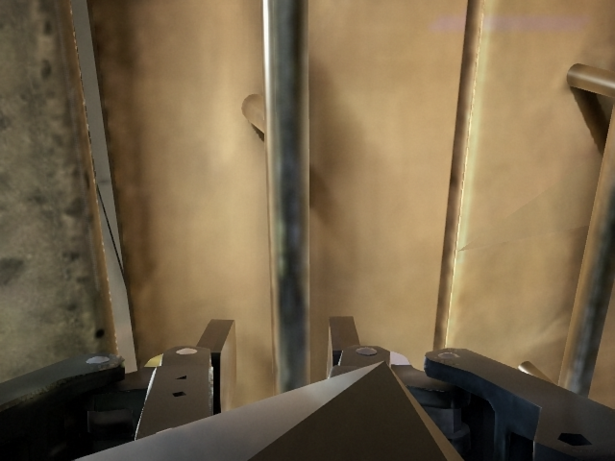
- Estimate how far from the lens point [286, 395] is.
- Depth: 6.3 centimeters.
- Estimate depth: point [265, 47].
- About 15.7 centimeters from the camera.
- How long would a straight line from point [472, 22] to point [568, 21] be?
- Roughly 3.7 centimeters in a straight line.
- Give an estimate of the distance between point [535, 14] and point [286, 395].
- I get 19.4 centimeters.
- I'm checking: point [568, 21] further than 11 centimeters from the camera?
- yes
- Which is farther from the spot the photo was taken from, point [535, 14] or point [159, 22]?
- Point [535, 14] is further away.
